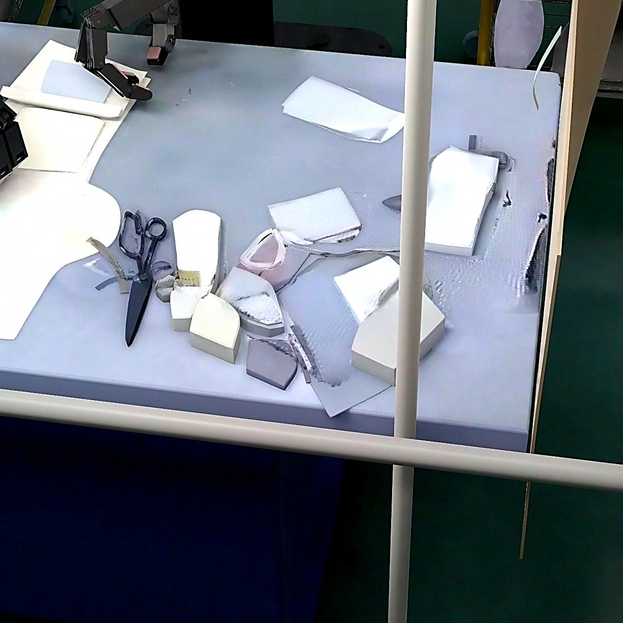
the curved grey-beige strip at (x=113, y=263) to the dark grey block at (x=268, y=359) dist: 0.29 metres
the pale blue cloth at (x=324, y=330) distance from lens: 2.13 metres
far object the point at (x=455, y=588) vs the curved grey-beige strip at (x=113, y=263): The point at (x=455, y=588)
true distance the point at (x=481, y=572) to the point at (x=455, y=588): 0.06 metres
the point at (x=15, y=488) distance to camera: 2.41 metres
range to the dark grey block at (x=268, y=359): 2.07 metres
